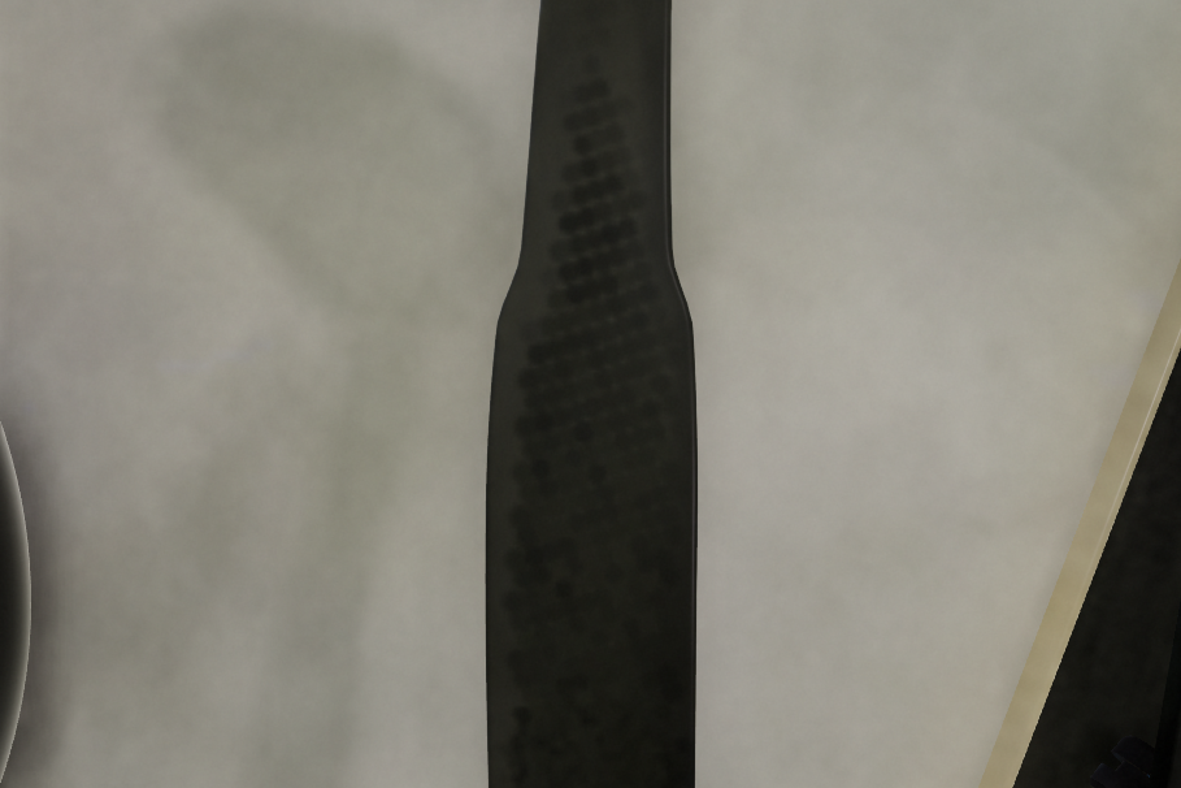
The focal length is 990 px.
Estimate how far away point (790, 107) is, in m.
0.207
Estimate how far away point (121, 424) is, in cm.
20.5
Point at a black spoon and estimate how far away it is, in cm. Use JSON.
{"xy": [626, 343], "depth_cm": 11.8}
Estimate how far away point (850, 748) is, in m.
0.210
